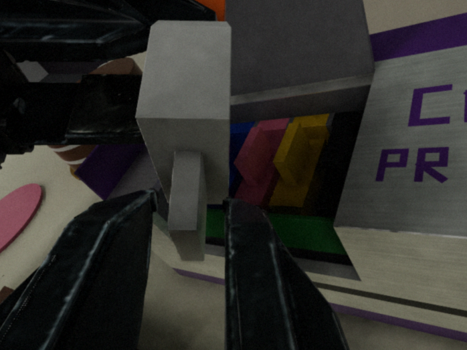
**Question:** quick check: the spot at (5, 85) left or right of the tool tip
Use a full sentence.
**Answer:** In this image, the spot at (5, 85) sits on the gripper's left.

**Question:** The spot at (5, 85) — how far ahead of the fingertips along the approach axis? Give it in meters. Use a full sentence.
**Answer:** The spot at (5, 85) lies ahead of the gripper tips, along the gripper axis, by 0.056 m.

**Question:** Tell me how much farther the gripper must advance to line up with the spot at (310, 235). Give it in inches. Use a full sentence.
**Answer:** The spot at (310, 235) lies ahead of the gripper tips, along the gripper axis, by 1.7 in.

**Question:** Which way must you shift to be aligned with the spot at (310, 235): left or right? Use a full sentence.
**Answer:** From the hand's current position, the spot at (310, 235) is to the right.

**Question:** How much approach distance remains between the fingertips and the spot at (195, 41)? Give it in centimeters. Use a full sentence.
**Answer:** The approach-axis offset between the TCP and the spot at (195, 41) is 0.7 cm.

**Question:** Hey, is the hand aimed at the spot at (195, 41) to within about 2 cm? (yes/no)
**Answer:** No

